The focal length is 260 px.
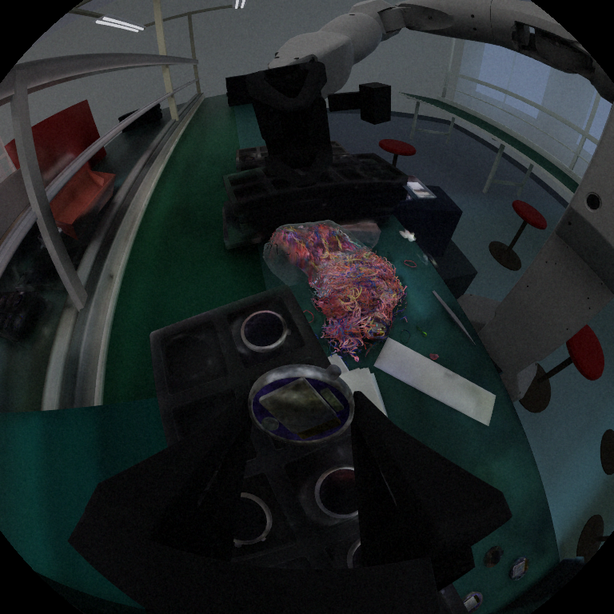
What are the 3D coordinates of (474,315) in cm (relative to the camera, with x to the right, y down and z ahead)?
(63.0, 3.2, 84.5)

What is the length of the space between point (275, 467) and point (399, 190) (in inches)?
22.53

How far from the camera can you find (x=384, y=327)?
0.427 meters

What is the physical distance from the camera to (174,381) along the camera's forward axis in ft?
0.736

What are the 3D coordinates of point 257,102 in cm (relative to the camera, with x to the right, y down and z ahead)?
(-4.4, -18.2, 18.0)

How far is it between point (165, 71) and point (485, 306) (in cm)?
208.0

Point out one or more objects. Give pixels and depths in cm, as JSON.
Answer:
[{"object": "white paper strip", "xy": [447, 388], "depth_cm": 36.4}]

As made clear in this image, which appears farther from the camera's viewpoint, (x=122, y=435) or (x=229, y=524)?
(x=122, y=435)

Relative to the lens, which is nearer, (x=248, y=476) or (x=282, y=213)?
(x=248, y=476)

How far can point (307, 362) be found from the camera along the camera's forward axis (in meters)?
0.237

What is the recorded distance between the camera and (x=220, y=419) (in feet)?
0.259

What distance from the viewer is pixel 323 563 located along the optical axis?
0.414 feet

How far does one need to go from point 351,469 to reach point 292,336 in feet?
0.449

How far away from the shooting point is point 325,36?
0.246 metres

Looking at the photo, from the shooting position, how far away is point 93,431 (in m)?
0.195

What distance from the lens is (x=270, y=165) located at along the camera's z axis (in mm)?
223

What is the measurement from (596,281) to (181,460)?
24.17 inches
